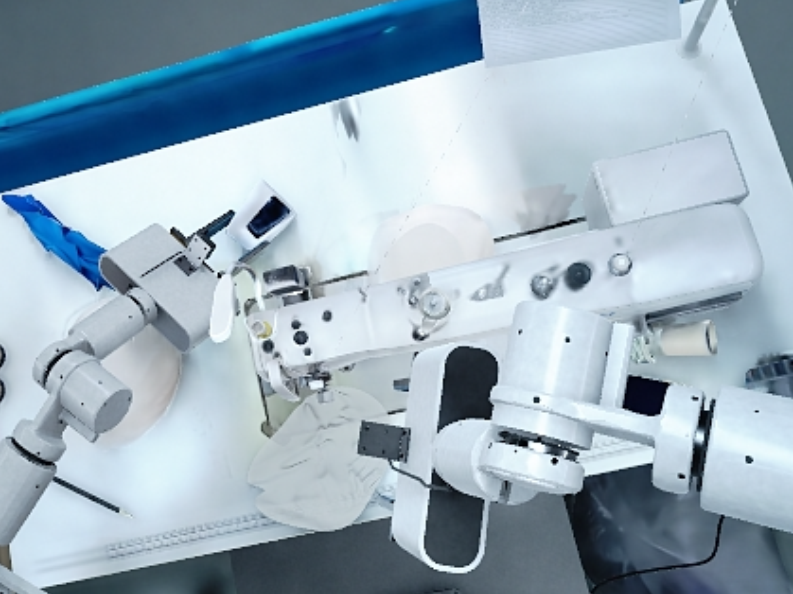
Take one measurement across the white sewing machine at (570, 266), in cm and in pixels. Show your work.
True span ~ 53.7 cm
Endpoints: (251, 355), (747, 217)
Span in the image = sqrt((747 - 251)**2 + (355 - 217)**2) = 515 px
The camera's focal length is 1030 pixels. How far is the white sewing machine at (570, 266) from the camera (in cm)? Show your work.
Depth = focal length * true span / span in the image = 1030 * 53.7 / 515 = 107.4 cm
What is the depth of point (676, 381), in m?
1.225
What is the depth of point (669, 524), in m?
1.651
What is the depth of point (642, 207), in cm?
108.1
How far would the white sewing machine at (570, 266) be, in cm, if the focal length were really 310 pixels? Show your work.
Depth = focal length * true span / span in the image = 310 * 53.7 / 515 = 32.3 cm
